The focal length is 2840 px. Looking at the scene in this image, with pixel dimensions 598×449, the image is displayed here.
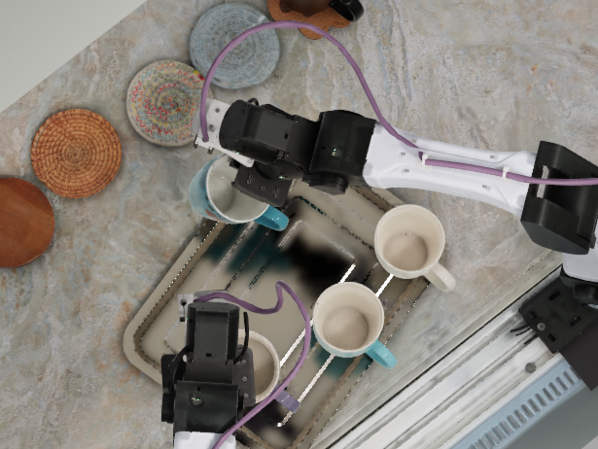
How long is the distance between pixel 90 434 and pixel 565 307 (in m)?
0.58

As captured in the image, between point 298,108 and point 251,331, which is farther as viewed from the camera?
point 298,108

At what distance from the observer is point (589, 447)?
2.41 metres

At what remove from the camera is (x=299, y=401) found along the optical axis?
10.629ft

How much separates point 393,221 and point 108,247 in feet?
1.13

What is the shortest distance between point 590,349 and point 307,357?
338mm

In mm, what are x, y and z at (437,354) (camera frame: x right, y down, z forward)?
(165, 156, 3402)

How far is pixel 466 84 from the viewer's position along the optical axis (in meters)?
3.46

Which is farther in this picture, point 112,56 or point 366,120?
point 112,56

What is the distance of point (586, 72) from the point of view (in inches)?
136.26

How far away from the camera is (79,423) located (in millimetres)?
3368

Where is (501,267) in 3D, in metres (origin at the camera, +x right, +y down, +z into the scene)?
(0.243, 0.052, 3.413)

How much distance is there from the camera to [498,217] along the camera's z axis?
134.83 inches

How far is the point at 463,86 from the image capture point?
11.334 ft

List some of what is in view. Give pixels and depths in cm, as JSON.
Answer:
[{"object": "white cup", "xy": [420, 252], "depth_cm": 340.3}, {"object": "orange brown round coaster", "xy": [94, 159], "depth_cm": 342.4}]

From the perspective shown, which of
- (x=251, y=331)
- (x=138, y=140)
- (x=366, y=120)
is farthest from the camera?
(x=138, y=140)

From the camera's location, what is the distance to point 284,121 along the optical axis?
305.4 centimetres

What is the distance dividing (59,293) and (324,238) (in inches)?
12.73
